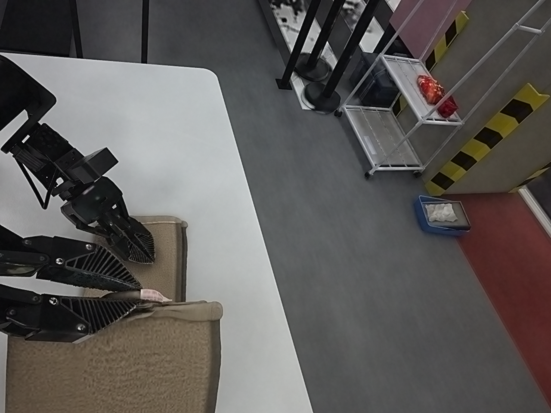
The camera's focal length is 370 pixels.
> Find the distance between point <499, 364> and the camera.
about 1.76 m
> Is it point <340, 409> or point <425, 287> that's farther from the camera?
point <425, 287>
> please estimate depth for the blue bin at <427, 224>
about 2.06 m
> Is it the rack at <395, 149> or point <379, 384> that's closer to the camera?
point <379, 384>
> What distance is point <45, 285> from the camera at?
about 0.62 m
